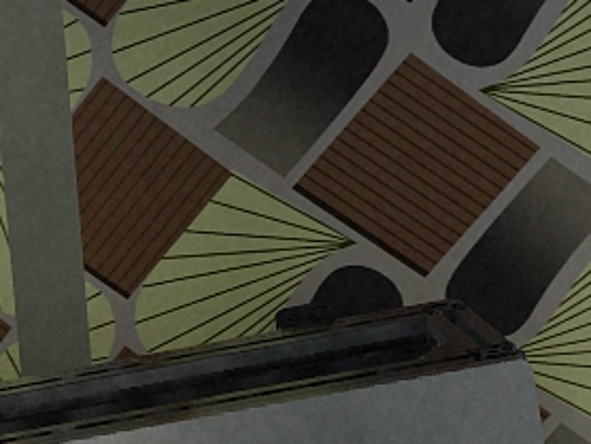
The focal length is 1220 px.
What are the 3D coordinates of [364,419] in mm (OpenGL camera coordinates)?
(38, -110, -688)

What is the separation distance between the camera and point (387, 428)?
27.19 inches

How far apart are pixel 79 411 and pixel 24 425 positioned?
3.9 cm

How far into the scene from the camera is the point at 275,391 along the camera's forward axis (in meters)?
0.711

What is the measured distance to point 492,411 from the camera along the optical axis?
0.695 meters

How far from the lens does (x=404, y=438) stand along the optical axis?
0.692 meters

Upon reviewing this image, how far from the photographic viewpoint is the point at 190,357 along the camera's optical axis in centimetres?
81.7

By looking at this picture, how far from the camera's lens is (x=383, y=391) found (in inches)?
27.07

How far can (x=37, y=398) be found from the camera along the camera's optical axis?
0.803 meters

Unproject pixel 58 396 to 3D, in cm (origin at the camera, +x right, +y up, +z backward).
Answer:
(-15.8, -11.7, -80.4)

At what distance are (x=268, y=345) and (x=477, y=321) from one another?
0.136 meters

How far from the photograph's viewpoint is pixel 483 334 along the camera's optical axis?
2.482ft

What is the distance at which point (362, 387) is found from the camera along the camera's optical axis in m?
0.687

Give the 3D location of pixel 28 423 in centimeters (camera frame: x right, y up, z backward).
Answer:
(-17.8, -13.6, -80.5)

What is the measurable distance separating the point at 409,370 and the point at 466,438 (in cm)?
4.8
